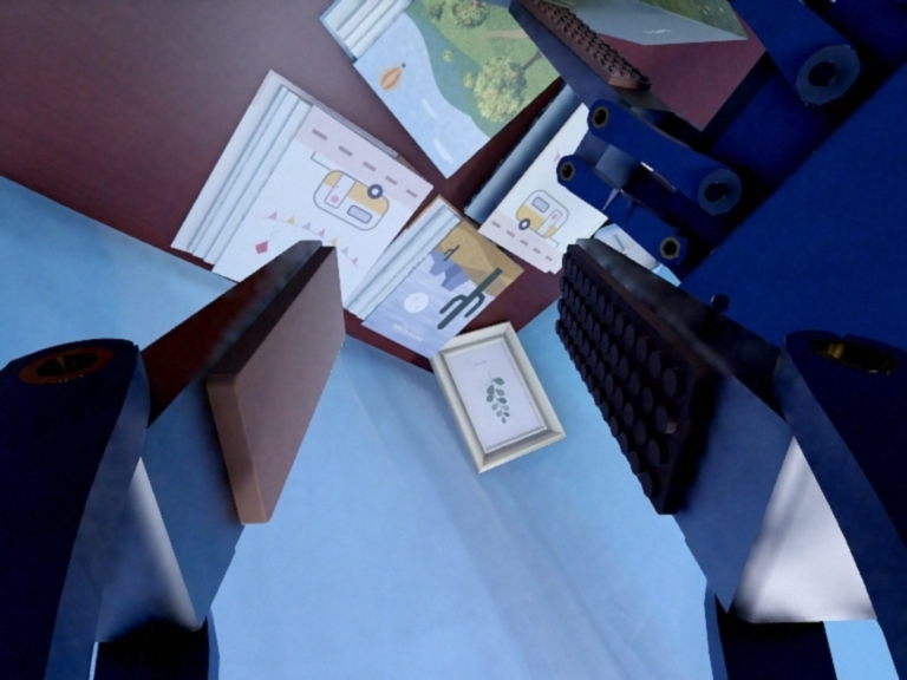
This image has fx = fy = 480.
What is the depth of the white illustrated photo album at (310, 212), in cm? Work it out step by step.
Physical size ~ 16.2 cm
Edges: (219, 157), (380, 254)
Apparent size = sqrt((380 - 219)**2 + (254 - 157)**2) = 188 px
Distance = focal length * physical size / apparent size = 480 * 16.2 / 188 = 41.4 cm
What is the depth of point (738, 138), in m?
0.115
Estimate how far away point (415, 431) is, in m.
0.576
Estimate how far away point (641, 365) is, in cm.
6.2
